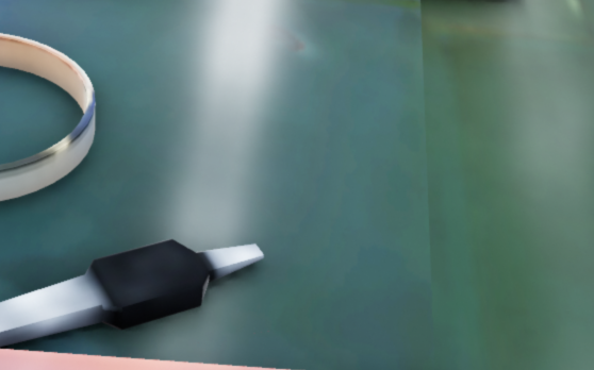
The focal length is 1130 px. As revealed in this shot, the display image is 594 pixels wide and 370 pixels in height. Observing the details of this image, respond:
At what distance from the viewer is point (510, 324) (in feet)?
1.141

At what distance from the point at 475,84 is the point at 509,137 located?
0.119 ft

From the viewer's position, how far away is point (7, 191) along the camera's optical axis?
353 millimetres

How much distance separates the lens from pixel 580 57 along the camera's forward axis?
483 millimetres

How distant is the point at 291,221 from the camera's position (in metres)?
0.362

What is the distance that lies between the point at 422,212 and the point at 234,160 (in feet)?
0.215

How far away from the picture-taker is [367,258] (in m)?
0.352

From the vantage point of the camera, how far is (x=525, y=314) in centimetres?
35.2

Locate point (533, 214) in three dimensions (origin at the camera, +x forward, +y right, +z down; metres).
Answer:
(0.393, 0.083, 0.010)

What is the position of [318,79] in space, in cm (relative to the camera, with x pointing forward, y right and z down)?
(43.0, 0.8, -4.0)

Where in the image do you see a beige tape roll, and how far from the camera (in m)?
[67, 151], 0.362 m

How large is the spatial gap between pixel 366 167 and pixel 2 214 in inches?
4.76

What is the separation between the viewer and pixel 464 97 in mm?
447

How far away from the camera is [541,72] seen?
18.46 inches
